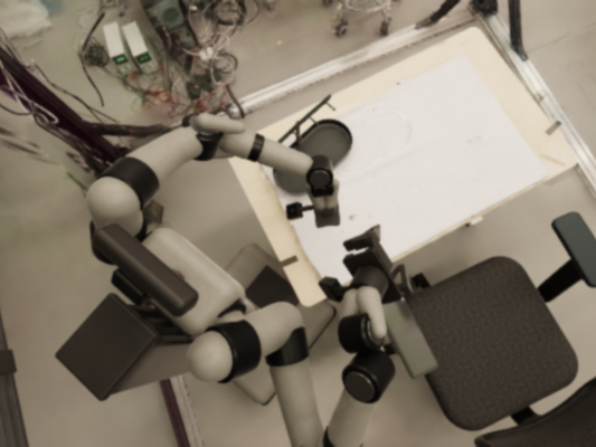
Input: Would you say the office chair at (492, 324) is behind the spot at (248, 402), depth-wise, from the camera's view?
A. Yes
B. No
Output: B
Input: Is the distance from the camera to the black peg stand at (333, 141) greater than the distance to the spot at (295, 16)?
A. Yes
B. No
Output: B
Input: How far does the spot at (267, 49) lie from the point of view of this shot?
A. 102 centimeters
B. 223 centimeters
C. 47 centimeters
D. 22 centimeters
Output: B
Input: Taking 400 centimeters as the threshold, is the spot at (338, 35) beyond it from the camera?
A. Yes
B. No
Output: B
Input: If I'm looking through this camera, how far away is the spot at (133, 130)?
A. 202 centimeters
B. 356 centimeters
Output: A
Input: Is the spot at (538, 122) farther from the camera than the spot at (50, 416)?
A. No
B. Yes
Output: A
